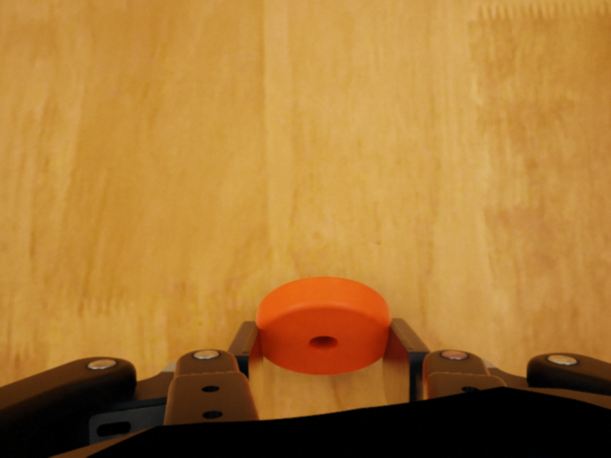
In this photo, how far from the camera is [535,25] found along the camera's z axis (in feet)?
0.637

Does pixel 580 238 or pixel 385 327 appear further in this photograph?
pixel 580 238

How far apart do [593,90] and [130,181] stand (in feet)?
0.568

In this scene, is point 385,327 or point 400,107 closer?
point 385,327

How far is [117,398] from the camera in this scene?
9.1 centimetres

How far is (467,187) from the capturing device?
185 mm

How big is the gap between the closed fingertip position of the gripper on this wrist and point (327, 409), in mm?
36

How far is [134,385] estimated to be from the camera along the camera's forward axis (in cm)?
9.5

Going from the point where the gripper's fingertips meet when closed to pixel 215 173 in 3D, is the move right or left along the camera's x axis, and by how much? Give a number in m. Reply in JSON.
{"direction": "left", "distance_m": 0.037}

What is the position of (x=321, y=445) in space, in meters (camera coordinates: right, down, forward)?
(0.001, 0.008, 0.018)

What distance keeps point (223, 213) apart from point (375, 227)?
0.054 m

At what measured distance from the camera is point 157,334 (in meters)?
0.176

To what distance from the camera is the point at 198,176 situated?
184mm

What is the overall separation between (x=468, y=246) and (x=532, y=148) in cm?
4.4

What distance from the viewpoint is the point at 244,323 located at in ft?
0.459

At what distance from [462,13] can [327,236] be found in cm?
10.0

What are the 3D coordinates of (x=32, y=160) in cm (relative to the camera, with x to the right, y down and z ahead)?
(-9.8, -2.5, 18.4)

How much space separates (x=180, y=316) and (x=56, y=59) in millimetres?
105

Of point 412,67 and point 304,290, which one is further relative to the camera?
point 412,67

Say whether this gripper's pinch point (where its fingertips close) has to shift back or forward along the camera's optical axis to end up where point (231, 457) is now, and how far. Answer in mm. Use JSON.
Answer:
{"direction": "back", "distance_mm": 129}

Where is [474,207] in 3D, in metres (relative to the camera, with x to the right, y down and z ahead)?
(0.060, -0.008, 0.184)

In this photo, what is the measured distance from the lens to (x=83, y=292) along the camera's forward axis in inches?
6.98

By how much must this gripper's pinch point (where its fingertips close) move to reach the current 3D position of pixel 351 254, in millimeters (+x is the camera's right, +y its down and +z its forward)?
(11, -27, 34)

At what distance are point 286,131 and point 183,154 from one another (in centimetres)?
3.8

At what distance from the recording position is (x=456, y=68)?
191mm
